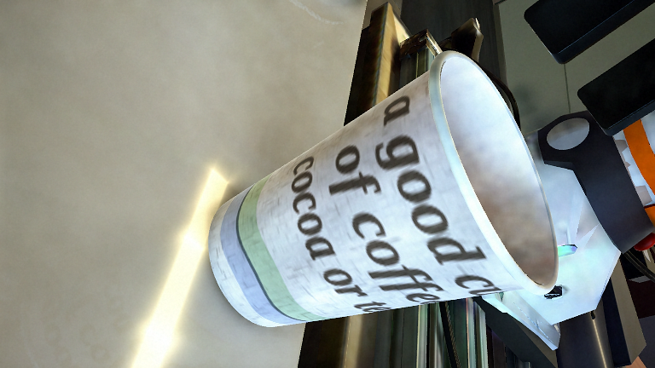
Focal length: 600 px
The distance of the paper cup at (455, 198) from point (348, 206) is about 0.037 metres.
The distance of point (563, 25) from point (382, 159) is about 0.067 metres.
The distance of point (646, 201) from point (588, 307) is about 0.149 metres.
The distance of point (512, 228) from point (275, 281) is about 0.094 metres.
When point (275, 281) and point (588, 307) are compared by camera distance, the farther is point (588, 307).
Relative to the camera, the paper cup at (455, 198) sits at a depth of 0.172 metres.
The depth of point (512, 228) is 0.235 metres.
